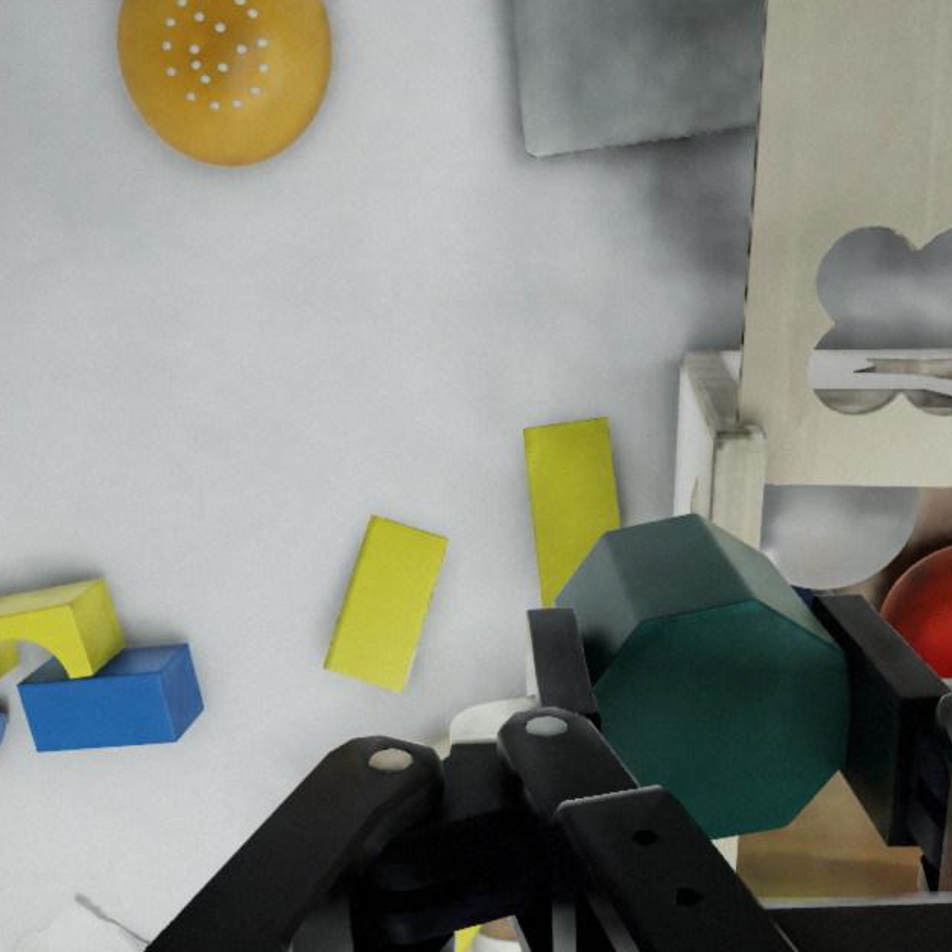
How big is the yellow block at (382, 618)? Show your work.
Actual size ≈ 6.0 cm
Edge pixels: (363, 681), (411, 526)
Apparent size = √((411 − 363)² + (681 − 526)²) = 162 px
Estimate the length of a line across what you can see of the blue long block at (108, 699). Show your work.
Actual size ≈ 6.8 cm
Edge pixels: (22, 708), (200, 690)
Apparent size = √((200 − 22)² + (708 − 690)²) = 179 px
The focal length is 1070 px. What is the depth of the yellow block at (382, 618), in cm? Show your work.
Distance = focal length × actual size ÷ apparent size = 1070 × 6.0 ÷ 162 = 39.6 cm
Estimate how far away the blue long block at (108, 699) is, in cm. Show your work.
Distance = focal length × actual size ÷ apparent size = 1070 × 6.8 ÷ 179 = 40.6 cm
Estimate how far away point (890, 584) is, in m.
0.36
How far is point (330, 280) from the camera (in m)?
0.37
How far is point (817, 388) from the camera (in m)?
0.28
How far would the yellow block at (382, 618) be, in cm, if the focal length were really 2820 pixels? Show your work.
Distance = focal length × actual size ÷ apparent size = 2820 × 6.0 ÷ 162 = 104.4 cm
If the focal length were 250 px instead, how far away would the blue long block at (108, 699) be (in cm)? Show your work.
Distance = focal length × actual size ÷ apparent size = 250 × 6.8 ÷ 179 = 9.5 cm
